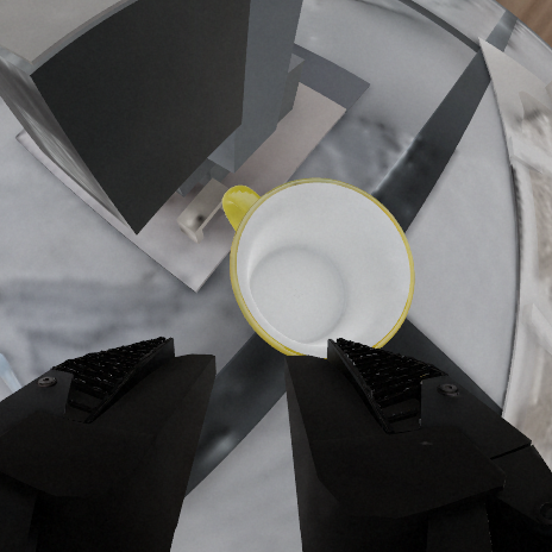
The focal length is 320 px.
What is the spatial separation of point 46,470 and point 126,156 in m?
0.090

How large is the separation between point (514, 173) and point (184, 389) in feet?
1.454

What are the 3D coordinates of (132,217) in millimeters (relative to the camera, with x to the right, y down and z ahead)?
(-57, -23, 116)

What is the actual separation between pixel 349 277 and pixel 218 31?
0.193m

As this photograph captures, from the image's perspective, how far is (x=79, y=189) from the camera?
23.8cm

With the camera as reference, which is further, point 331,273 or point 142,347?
point 331,273

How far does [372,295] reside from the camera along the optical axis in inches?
7.82

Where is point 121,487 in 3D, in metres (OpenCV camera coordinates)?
(-0.021, 0.029, 0.033)

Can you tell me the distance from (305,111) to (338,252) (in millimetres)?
159

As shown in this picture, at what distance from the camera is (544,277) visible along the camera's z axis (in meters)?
0.279

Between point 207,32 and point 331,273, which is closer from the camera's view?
point 207,32

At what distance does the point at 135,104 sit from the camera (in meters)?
0.075

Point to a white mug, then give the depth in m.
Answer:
(296, 275), 0.246 m

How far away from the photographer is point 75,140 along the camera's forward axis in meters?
0.064

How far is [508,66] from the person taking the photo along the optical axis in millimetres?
405

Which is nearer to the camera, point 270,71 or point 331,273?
point 270,71

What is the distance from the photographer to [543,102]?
0.394 meters

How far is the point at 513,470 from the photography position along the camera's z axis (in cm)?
3.2
